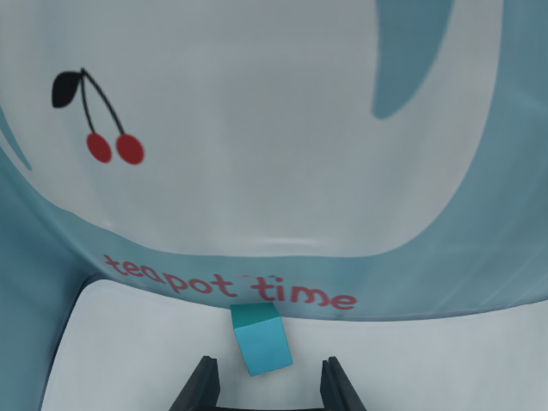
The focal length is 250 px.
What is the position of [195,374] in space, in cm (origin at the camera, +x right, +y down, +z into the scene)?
(-3.3, 7.1, 8.2)

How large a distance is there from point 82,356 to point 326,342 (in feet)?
0.637

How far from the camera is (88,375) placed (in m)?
0.118

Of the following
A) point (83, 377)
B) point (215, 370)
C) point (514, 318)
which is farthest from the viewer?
point (514, 318)

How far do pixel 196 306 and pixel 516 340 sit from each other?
0.963 feet

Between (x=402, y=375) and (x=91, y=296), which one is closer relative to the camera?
(x=402, y=375)

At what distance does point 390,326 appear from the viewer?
0.510 feet

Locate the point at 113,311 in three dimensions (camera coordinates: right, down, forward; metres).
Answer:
(-0.132, 0.088, 0.160)

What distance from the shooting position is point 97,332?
14.5 centimetres

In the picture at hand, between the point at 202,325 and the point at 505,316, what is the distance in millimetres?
273

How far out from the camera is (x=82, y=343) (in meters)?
0.135

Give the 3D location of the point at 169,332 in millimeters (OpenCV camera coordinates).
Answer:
(-77, 94, 154)

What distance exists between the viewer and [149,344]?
14.5 centimetres

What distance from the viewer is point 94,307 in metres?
0.159

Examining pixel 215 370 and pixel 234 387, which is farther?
pixel 234 387

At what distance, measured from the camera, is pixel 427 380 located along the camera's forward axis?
0.398 ft

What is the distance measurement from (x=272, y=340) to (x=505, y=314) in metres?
0.223

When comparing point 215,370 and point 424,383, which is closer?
point 215,370

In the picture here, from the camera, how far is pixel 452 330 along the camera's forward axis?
0.476 feet

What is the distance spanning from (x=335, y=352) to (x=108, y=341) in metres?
0.172

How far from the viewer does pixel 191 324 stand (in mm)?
159

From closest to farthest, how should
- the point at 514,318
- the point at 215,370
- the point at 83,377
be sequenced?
the point at 215,370 < the point at 83,377 < the point at 514,318
